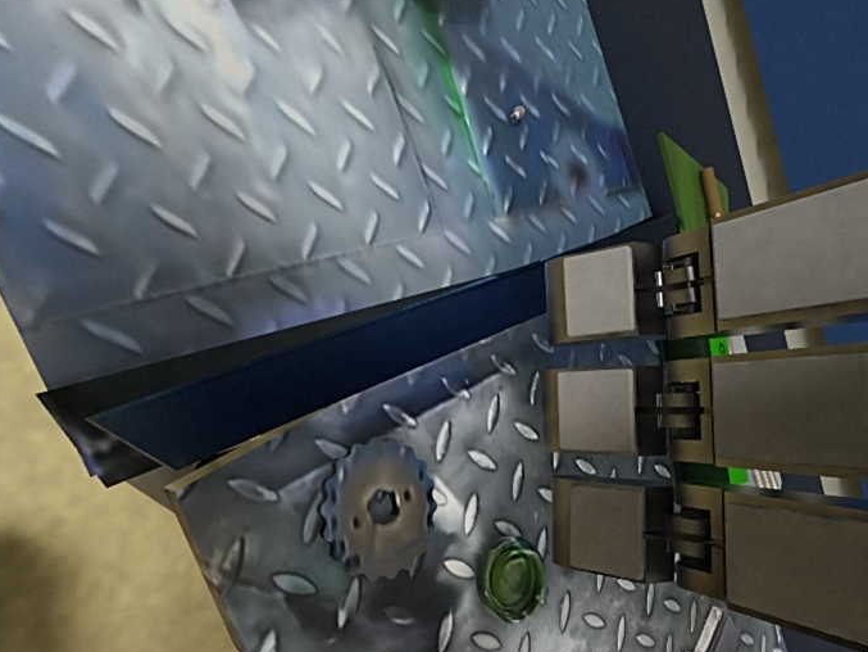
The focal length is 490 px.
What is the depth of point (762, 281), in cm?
12.2
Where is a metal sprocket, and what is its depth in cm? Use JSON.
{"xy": [354, 529], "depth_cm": 25.0}
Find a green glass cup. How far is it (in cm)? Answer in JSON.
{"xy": [508, 593], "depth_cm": 30.2}
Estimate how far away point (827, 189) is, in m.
0.112
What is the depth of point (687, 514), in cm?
14.6
